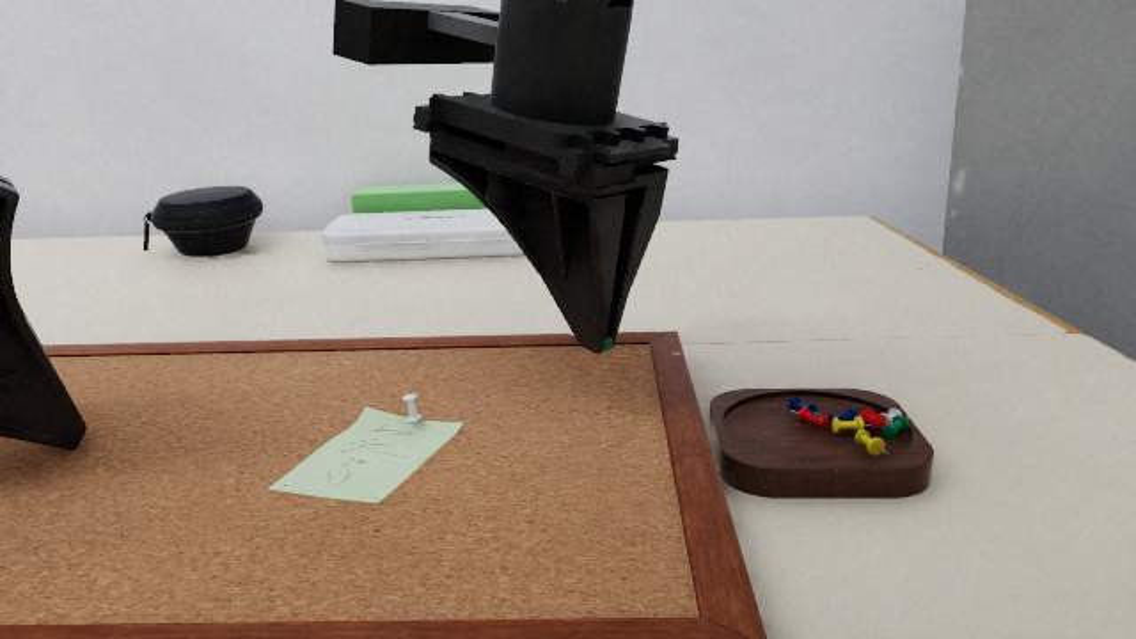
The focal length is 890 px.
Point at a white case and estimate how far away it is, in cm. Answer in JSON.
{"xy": [407, 235], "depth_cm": 79.0}
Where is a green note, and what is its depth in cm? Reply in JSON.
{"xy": [373, 455], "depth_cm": 38.6}
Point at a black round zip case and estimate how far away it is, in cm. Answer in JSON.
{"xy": [235, 210], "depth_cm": 82.6}
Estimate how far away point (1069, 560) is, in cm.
32.0
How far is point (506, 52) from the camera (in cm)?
37.6
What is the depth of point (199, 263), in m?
0.82
